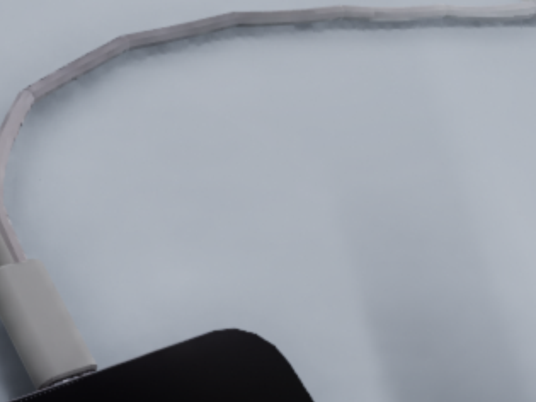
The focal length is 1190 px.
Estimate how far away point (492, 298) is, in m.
0.243
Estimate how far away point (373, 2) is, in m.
0.288
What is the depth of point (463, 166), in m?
0.265
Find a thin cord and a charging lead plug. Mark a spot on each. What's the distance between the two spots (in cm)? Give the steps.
Thin cord: pixel (254, 19), depth ≈ 26.0 cm
Charging lead plug: pixel (31, 312), depth ≈ 18.6 cm
Offset across the image ≈ 7.5 cm
Depth offset = 26.0 − 18.6 = 7.4 cm
Distance = √(offset across the image² + depth offset²) = √(7.5² + 7.4²) = 10.5 cm
